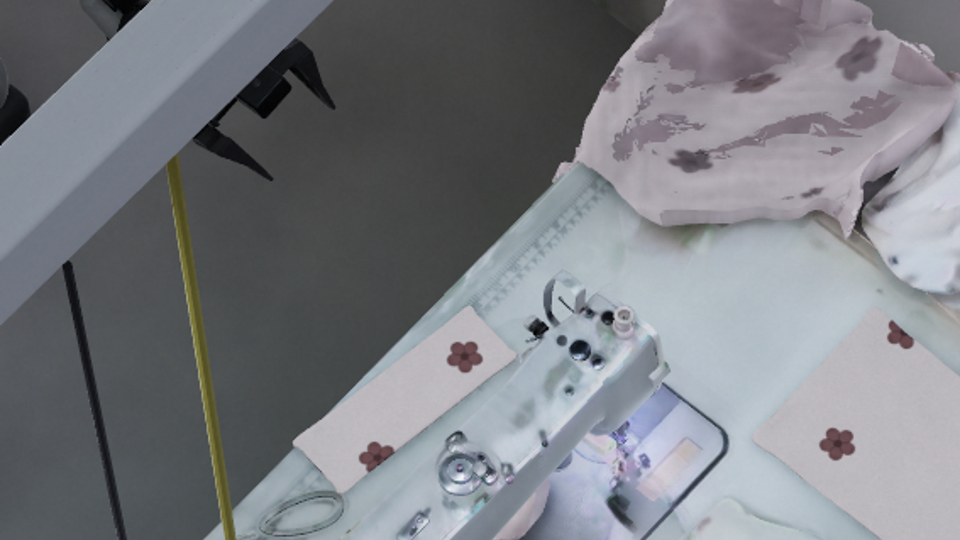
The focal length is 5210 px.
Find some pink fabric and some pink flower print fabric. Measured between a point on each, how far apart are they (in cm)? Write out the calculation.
Pink fabric: at (788, 126), depth: about 460.0 cm
Pink flower print fabric: at (938, 483), depth: about 448.6 cm
Difference across the image: about 34.0 cm
Depth difference = 460.0 - 448.6 = 11.4 cm
Distance = sqrt(difference across the image^2 + depth difference^2) = sqrt(34.0^2 + 11.4^2) = 35.9 cm
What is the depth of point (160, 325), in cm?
541.0
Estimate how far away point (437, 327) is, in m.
4.546
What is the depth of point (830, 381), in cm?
452.7
